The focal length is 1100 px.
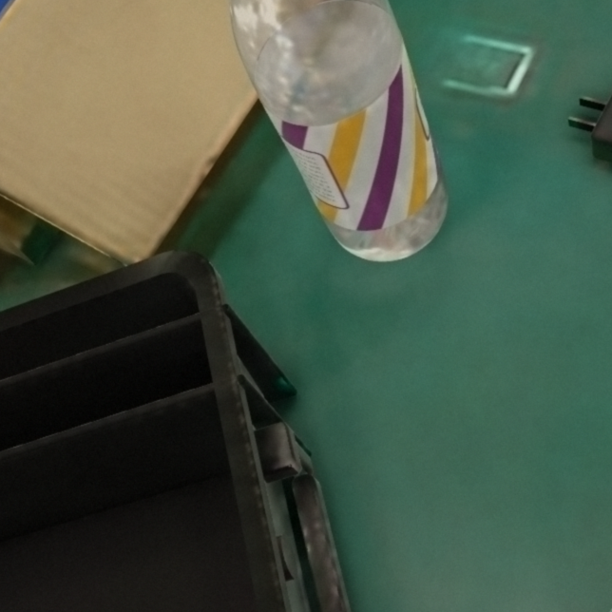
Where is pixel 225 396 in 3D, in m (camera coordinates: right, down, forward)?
(-0.032, 0.036, 0.432)

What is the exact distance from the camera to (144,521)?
1.683ft

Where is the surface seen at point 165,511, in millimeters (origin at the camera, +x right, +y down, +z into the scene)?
(-66, 97, 512)

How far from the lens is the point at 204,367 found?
0.487 metres

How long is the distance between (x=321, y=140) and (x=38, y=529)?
0.773 ft

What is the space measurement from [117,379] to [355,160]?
14.1 centimetres

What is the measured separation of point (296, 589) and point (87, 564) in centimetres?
11.5

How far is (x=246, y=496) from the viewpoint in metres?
0.411

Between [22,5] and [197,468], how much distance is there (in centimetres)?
24.1

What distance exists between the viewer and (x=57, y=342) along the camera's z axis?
0.492 m

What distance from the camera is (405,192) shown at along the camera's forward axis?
495 mm

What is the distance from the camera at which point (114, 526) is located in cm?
51.6

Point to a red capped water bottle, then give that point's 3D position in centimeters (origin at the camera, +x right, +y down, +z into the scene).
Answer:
(332,118), at (1.0, -7.4, 43.6)

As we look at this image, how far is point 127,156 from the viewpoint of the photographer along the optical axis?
0.540 m

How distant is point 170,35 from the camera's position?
555mm
